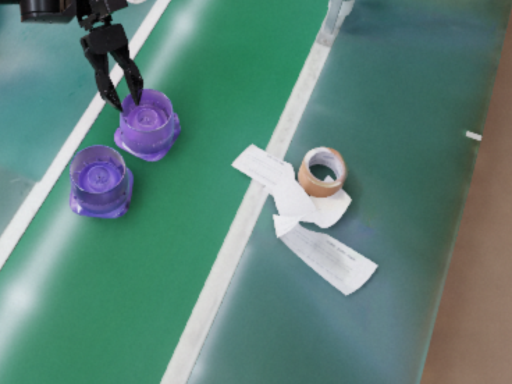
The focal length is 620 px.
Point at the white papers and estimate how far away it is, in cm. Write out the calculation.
Location: (255, 160)
Edge pixels: (242, 153), (374, 271)
Size in pixels = sqrt((374 - 242)^2 + (271 - 153)^2) = 177 px
True size ≈ 39.4 cm
Depth = focal length * true size / size in pixels = 620 * 39.4 / 177 = 138.0 cm
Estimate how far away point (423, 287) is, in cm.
129.8
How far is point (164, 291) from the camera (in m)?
1.277
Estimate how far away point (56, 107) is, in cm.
149.1
